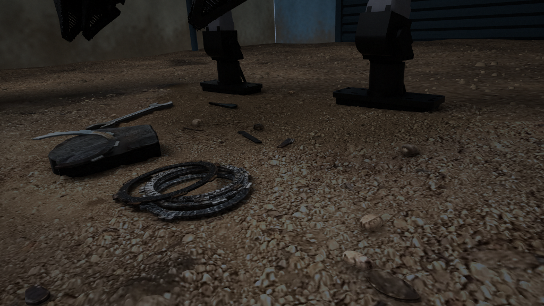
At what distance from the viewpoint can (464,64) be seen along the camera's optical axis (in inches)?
52.19

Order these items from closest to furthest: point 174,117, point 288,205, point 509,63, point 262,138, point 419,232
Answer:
point 419,232 < point 288,205 < point 262,138 < point 174,117 < point 509,63

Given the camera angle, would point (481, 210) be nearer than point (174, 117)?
Yes

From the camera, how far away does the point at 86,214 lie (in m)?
0.35

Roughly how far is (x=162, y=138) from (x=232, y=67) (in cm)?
39.8

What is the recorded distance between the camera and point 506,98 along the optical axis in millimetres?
656

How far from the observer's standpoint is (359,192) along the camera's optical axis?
13.81 inches

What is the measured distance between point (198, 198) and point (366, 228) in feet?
0.54

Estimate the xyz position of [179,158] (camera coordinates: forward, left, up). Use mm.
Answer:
(503, 135, -8)

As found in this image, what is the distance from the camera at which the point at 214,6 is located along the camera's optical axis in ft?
1.43

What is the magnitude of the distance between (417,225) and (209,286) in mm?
170

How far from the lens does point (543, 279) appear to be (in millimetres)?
210

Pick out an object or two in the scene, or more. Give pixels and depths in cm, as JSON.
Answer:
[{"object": "silver open end wrench", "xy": [144, 111], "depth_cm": 75.6}, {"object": "broken clutch plate", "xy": [116, 144], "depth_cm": 48.3}, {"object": "mottled grey clutch plate", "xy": [151, 209], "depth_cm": 34.3}]

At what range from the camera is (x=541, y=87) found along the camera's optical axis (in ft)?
2.48

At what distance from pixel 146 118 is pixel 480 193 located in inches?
24.51

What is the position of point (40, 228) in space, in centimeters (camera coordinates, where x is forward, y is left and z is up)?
(32.8, 22.0, -7.2)

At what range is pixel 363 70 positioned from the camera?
4.429 feet

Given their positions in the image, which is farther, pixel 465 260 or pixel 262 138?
pixel 262 138
